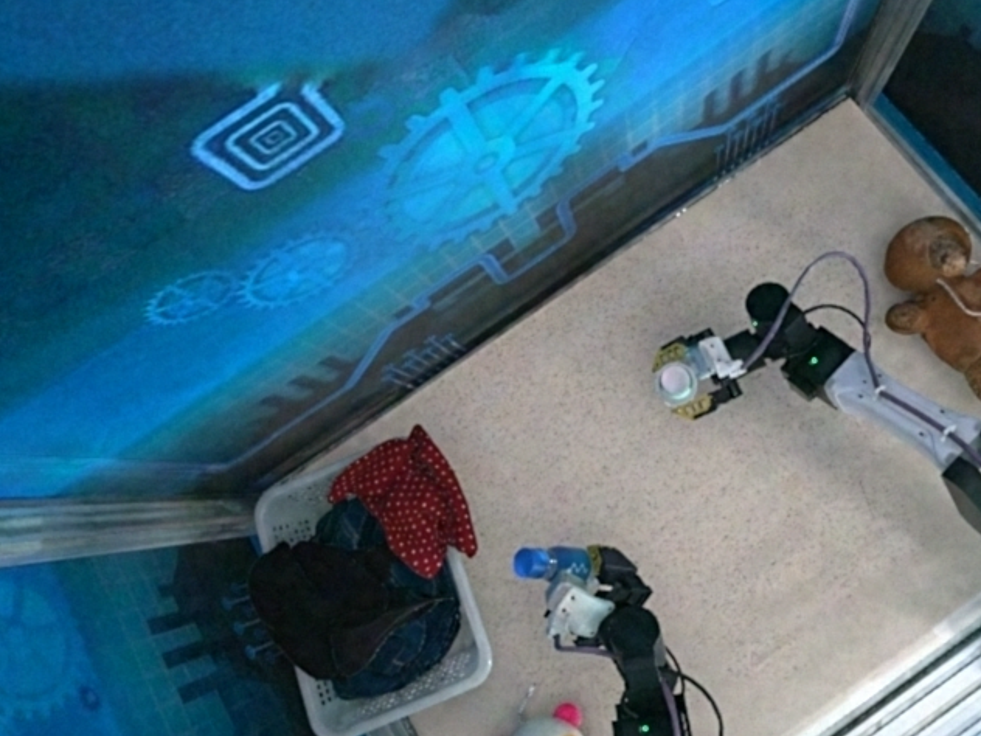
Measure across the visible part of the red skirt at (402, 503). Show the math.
True size ≈ 18.7 cm
Edges: (368, 451), (442, 563)
Apparent size = √((442 - 368)² + (563 - 451)²) = 134 px
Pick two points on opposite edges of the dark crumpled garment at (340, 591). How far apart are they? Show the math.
True size ≈ 18.2 cm
Edges: (301, 540), (381, 643)
Apparent size = √((381 - 301)² + (643 - 540)²) = 130 px
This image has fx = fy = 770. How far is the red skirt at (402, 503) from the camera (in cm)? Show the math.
Depth = focal length × true size / apparent size = 770 × 18.7 / 134 = 107.5 cm
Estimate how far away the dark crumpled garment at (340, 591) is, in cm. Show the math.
Depth = focal length × true size / apparent size = 770 × 18.2 / 130 = 107.8 cm
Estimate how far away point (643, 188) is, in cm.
113.5
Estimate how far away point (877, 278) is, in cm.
119.2
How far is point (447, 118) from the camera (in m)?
0.68
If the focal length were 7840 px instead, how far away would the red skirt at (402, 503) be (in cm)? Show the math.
Depth = focal length × true size / apparent size = 7840 × 18.7 / 134 = 1094.1 cm
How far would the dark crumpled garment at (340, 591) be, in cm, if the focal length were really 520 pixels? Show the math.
Depth = focal length × true size / apparent size = 520 × 18.2 / 130 = 72.8 cm
